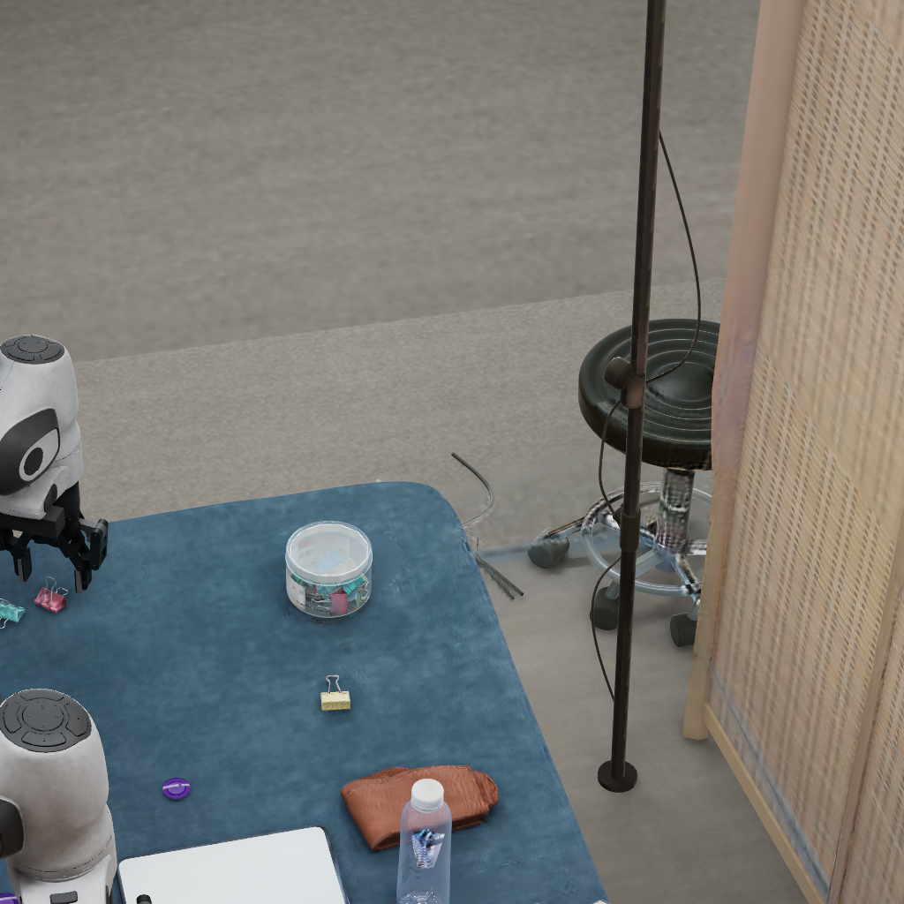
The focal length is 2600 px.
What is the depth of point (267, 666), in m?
2.979
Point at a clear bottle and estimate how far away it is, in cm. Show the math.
Position in the image: (416, 835)
Opposite edges: (400, 851), (450, 853)
Apparent span = √((450 - 400)² + (853 - 851)²) = 50 px
Physical span ≈ 5.1 cm
Distance from the camera = focal length · physical span / apparent span = 2600 · 5.1 / 50 = 265.2 cm
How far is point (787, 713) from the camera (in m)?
3.605
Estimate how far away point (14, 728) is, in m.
1.986
